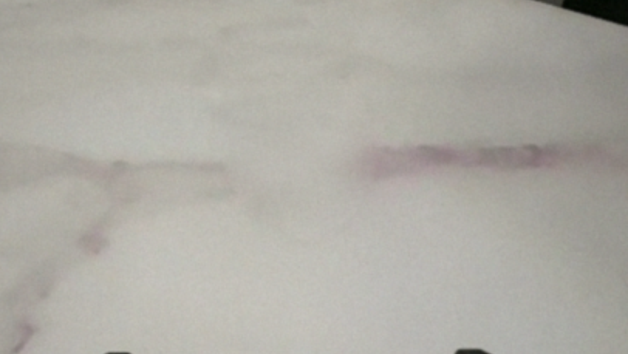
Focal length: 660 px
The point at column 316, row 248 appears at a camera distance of 412 millimetres.
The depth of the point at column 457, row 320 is 392 millimetres.
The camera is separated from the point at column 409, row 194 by 441 millimetres.
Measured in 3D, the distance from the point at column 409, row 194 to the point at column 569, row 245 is 108 millimetres.
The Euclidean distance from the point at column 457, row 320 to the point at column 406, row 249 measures 54 millimetres.
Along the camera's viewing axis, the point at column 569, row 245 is 429 millimetres out.
